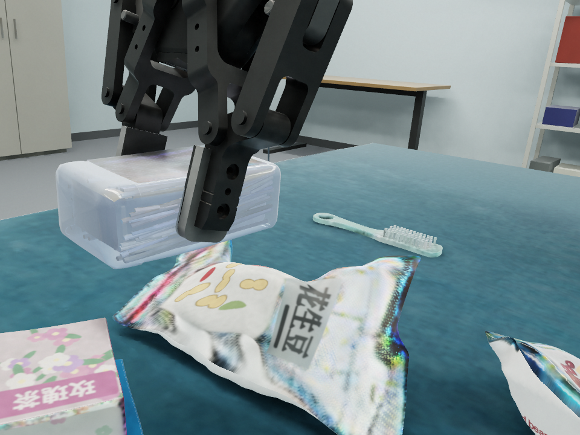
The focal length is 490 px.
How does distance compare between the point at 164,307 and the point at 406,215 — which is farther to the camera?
the point at 406,215

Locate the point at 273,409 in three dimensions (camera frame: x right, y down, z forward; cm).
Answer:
(-1.0, 11.3, 28.9)

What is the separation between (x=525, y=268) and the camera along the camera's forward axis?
52.5 centimetres

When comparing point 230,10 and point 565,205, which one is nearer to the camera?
point 230,10

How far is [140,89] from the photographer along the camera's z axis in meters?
0.220

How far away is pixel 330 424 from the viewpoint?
0.267 m

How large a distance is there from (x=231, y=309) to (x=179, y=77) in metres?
0.142

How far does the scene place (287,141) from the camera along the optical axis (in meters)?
0.183

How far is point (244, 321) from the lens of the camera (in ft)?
0.948

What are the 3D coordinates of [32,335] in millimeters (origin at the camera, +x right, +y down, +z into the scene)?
(-105, 48, 192)

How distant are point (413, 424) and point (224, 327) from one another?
12.3 cm

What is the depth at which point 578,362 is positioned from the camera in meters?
0.293

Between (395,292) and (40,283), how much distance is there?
0.987ft

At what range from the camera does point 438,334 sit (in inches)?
15.18

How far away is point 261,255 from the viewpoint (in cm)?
50.3

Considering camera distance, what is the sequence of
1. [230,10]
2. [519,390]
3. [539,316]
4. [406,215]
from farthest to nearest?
[406,215] → [539,316] → [519,390] → [230,10]

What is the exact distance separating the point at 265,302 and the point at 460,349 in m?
0.167
